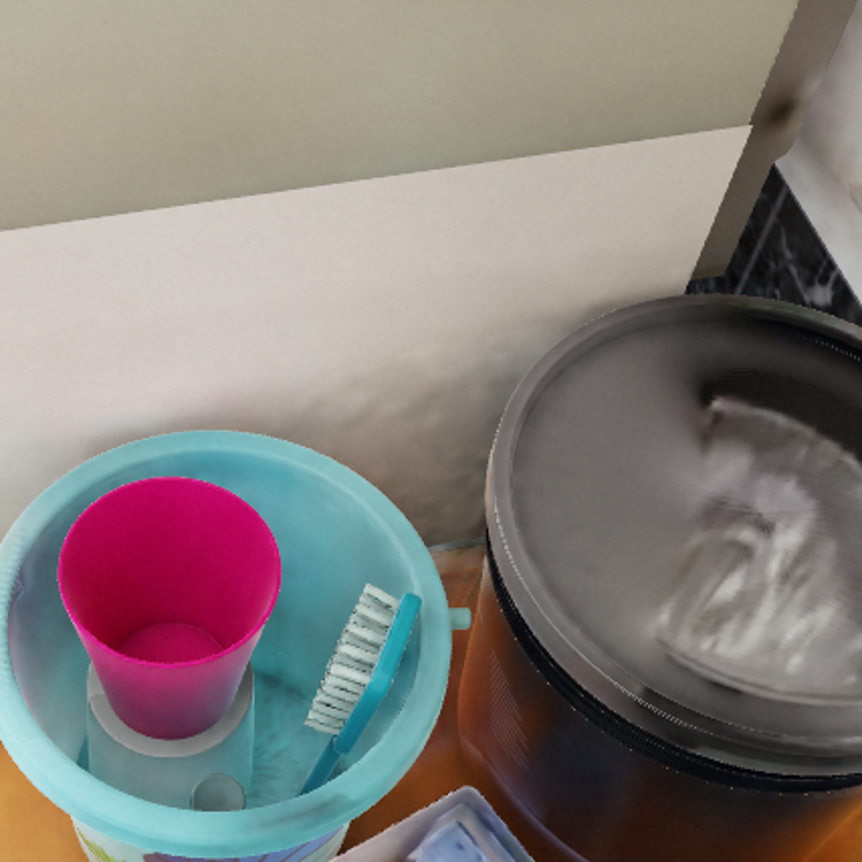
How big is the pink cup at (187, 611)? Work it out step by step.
Actual span ≈ 10.5 cm
Endpoints: (129, 484), (229, 704)
Span in the image = √((229 - 129)² + (704 - 484)²) = 242 px
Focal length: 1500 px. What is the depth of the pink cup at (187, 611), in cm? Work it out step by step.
Distance from the camera = focal length · actual span / span in the image = 1500 · 10.5 / 242 = 65.1 cm
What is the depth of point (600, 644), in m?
0.585
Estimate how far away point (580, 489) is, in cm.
62.7
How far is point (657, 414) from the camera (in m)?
0.651
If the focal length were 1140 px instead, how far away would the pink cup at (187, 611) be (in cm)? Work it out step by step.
Distance from the camera = focal length · actual span / span in the image = 1140 · 10.5 / 242 = 49.5 cm
